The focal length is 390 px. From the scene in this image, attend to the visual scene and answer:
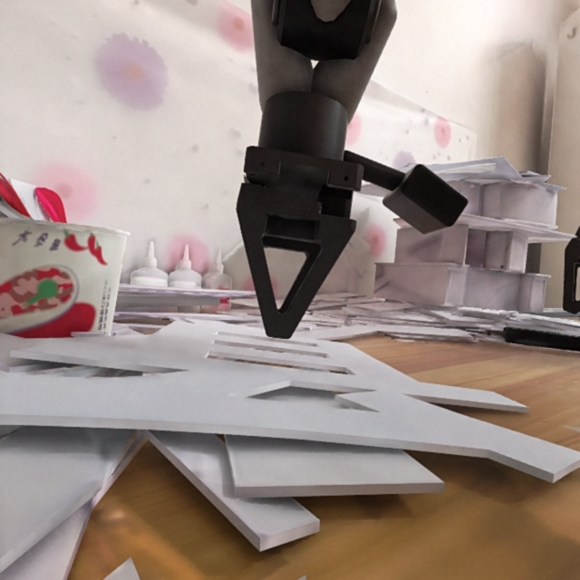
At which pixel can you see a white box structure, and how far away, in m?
(459,246), 0.592 m

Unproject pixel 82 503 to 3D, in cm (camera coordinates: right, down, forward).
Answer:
(-5.2, 5.4, 9.8)

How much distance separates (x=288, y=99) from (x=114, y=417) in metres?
0.197

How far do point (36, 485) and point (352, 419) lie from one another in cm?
10.1

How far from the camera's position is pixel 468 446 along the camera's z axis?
0.137m

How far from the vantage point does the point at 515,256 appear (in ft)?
2.029

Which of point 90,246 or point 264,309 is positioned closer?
point 264,309

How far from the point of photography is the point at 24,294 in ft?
0.816

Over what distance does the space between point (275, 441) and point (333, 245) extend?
4.63 inches

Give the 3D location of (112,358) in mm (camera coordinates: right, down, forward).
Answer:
(-86, 33, 188)

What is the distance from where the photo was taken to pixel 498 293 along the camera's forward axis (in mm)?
658

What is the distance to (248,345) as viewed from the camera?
29.3cm

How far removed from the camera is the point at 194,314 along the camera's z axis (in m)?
0.459

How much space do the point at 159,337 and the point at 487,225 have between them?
0.539 metres

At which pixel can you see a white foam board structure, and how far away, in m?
(463, 279), 0.602 m

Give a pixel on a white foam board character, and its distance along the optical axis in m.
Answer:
(383, 402), 0.179 m

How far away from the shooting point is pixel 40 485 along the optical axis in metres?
0.098

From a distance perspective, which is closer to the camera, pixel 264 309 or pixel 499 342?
pixel 264 309

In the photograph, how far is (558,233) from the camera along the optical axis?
0.636m
